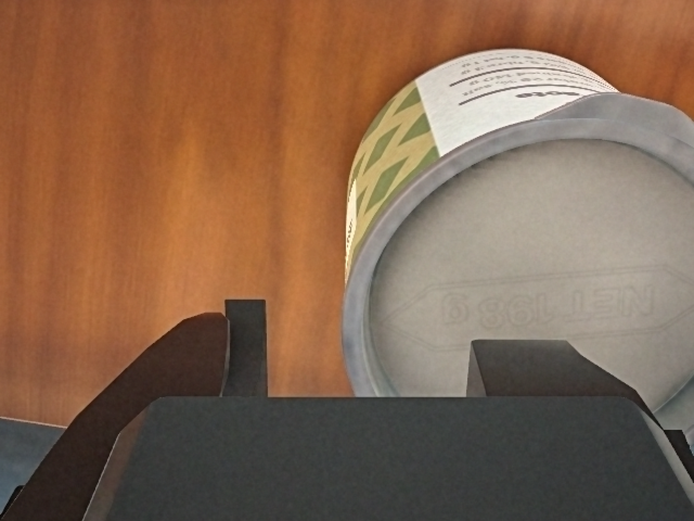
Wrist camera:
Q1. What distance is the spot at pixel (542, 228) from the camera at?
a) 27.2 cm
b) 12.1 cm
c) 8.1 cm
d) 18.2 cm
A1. b) 12.1 cm

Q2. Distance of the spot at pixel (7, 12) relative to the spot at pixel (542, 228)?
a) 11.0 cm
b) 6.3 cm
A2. a) 11.0 cm

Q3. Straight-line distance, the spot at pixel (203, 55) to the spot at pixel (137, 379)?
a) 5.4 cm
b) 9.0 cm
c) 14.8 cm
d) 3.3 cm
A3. b) 9.0 cm

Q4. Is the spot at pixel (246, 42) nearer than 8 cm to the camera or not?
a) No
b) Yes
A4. a) No

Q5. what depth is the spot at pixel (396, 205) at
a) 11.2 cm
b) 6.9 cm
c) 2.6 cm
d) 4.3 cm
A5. a) 11.2 cm

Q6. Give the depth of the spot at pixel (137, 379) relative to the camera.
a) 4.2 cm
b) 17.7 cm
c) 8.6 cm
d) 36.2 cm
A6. c) 8.6 cm

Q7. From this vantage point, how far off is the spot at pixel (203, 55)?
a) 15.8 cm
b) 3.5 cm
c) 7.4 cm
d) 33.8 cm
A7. a) 15.8 cm

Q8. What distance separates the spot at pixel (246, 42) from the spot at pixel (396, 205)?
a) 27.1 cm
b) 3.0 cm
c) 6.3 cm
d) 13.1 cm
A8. c) 6.3 cm

